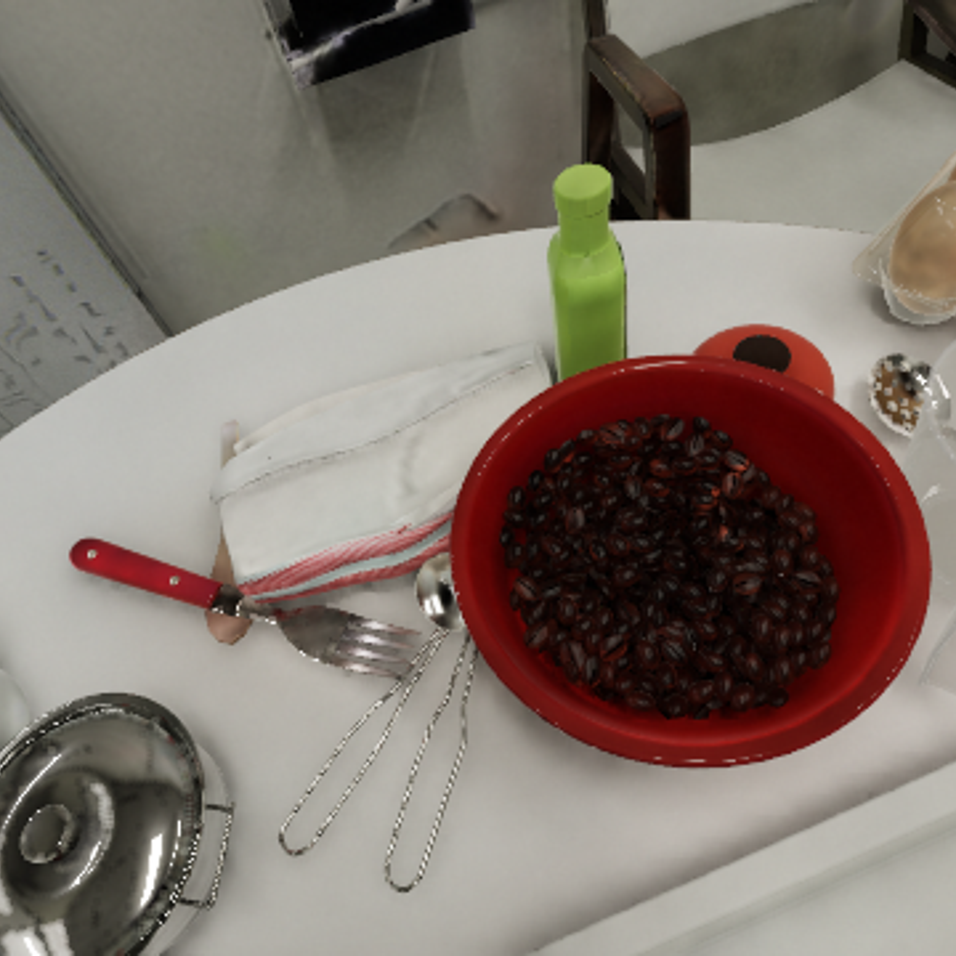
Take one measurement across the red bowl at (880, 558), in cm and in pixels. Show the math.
Physical size ≈ 16.0 cm
Opposite edges: (448, 561), (931, 561)
Apparent size = 931 - 448 = 483 px
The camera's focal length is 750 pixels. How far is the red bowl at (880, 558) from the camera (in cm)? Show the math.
Distance from the camera = focal length · physical size / apparent size = 750 · 16.0 / 483 = 24.8 cm
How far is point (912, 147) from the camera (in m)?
0.93
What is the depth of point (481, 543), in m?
0.29
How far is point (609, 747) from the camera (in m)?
0.23
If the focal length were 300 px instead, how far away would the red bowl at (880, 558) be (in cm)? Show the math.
Distance from the camera = focal length · physical size / apparent size = 300 · 16.0 / 483 = 9.9 cm
